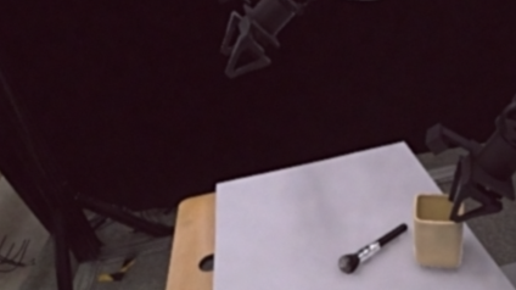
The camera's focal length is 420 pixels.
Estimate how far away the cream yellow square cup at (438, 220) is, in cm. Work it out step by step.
Real size ≈ 12.6 cm
Edge pixels: (438, 193), (438, 266)
Apparent size = 266 − 193 = 73 px
Distance from the camera = focal length × real size ÷ apparent size = 420 × 12.6 ÷ 73 = 72.5 cm
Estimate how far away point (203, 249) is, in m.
0.906
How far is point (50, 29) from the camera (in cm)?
148.5
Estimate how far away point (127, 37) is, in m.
1.535
